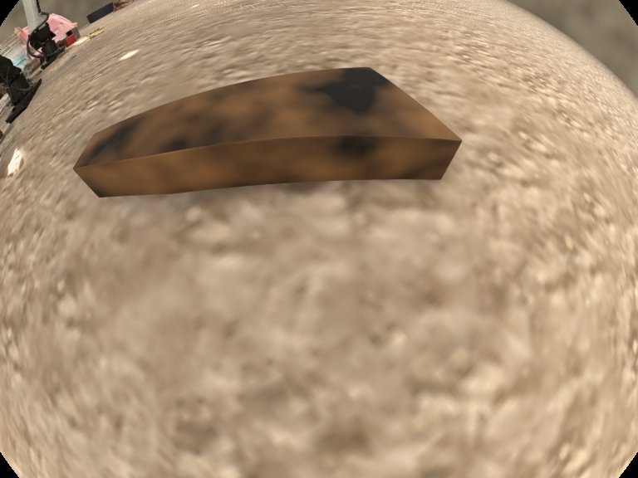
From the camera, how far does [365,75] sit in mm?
143

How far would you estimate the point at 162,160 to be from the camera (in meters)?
0.12

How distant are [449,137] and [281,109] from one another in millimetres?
88

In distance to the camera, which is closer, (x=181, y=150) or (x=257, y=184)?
(x=181, y=150)

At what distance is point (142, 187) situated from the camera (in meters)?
0.13

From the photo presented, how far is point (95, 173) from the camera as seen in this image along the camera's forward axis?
0.12m

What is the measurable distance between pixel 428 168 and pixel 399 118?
0.112 ft

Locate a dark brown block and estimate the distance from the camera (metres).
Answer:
(263,124), 0.118 metres

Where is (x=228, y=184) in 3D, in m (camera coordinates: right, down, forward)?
(-0.050, -0.030, 0.140)

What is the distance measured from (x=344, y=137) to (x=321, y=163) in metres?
0.02

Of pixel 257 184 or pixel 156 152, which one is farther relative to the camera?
pixel 257 184

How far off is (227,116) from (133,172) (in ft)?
0.21

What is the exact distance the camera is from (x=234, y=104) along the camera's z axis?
0.13m

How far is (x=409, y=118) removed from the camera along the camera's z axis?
0.405 feet

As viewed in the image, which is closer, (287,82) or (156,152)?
(156,152)

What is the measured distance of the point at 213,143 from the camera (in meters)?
0.11

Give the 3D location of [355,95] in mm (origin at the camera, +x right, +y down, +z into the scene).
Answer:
(20, -80, 132)

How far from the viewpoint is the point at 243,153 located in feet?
0.40
